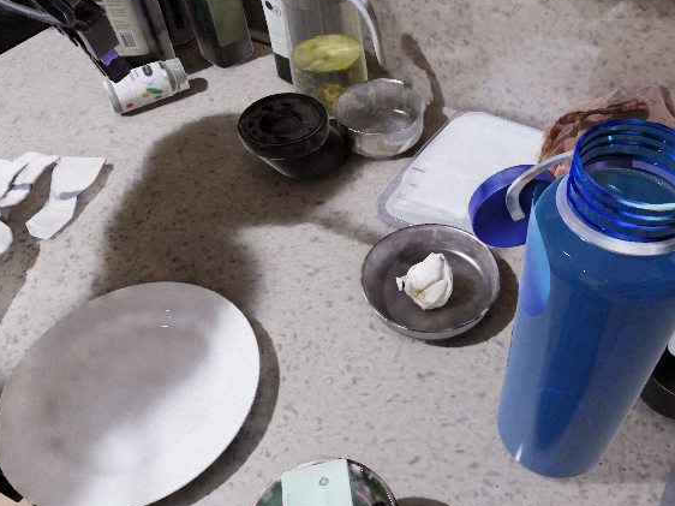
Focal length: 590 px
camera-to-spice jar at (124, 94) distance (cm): 80.5
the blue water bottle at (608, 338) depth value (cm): 28.5
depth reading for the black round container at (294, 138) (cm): 66.2
